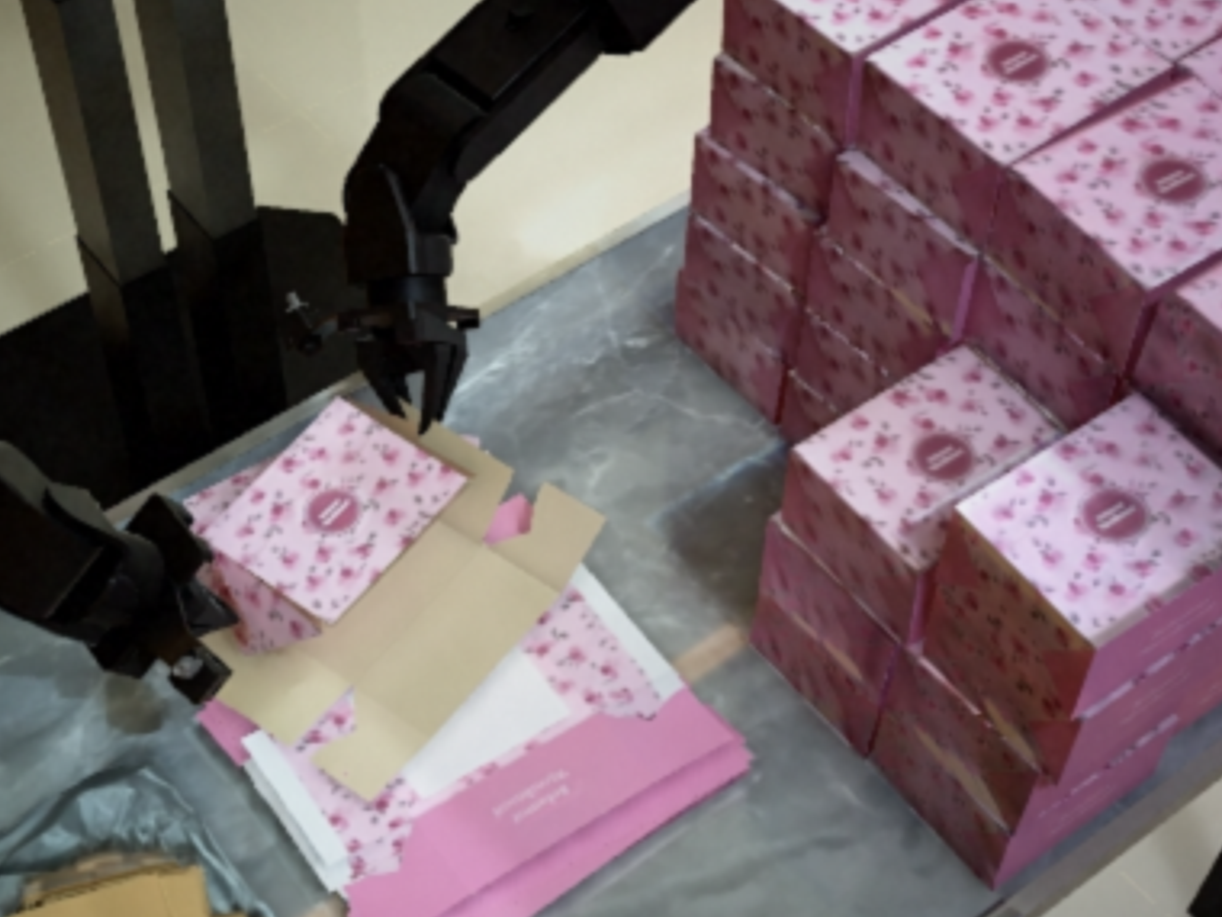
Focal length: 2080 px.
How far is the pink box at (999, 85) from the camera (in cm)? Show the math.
Physical span ≈ 15.7 cm
Edges: (897, 183), (1086, 3)
Span in the image = √((1086 − 897)² + (183 − 3)²) = 261 px
Distance = focal length × physical span / span in the image = 2080 × 15.7 / 261 = 125.1 cm
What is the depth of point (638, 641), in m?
1.42
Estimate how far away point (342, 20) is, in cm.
292.8
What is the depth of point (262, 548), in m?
1.38
